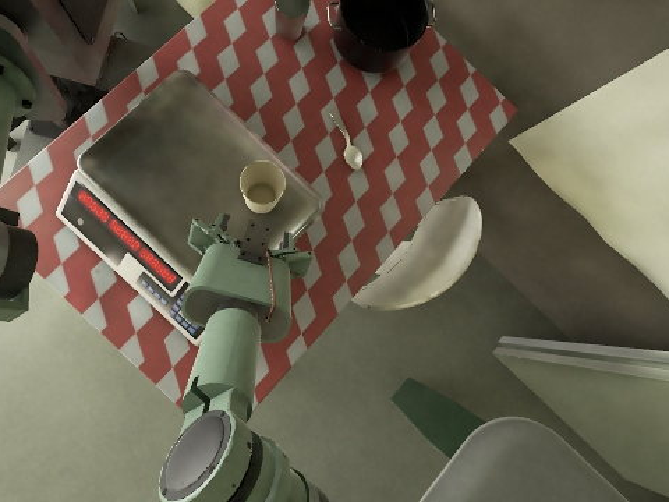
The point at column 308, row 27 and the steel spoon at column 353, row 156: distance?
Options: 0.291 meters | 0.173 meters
0.291 meters
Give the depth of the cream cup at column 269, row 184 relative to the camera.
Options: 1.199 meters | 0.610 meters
0.610 meters
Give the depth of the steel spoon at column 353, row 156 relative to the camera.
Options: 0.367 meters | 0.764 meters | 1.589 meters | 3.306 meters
0.764 meters
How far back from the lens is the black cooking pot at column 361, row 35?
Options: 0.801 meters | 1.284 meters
0.801 meters
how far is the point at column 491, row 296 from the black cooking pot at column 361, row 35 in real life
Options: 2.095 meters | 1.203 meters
1.203 meters
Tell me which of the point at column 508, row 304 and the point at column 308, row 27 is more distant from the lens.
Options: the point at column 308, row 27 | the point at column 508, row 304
the point at column 508, row 304
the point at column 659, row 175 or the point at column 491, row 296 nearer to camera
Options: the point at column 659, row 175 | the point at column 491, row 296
the point at column 659, row 175
